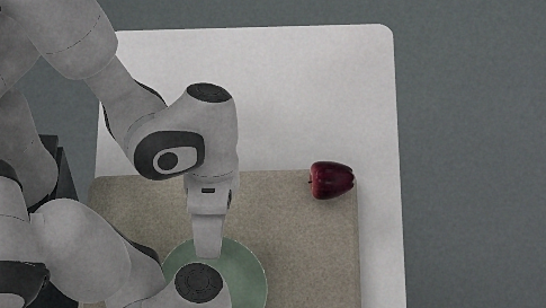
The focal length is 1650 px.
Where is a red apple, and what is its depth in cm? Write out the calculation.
Location: (321, 175)
Opposite edges: (309, 181), (353, 181)
Apparent size = 353 − 309 = 44 px
Physical size ≈ 7.6 cm
Distance = focal length × physical size ÷ apparent size = 1650 × 7.6 ÷ 44 = 285.0 cm
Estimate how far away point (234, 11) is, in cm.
403.2
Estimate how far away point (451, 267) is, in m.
3.65
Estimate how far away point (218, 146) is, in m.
2.54
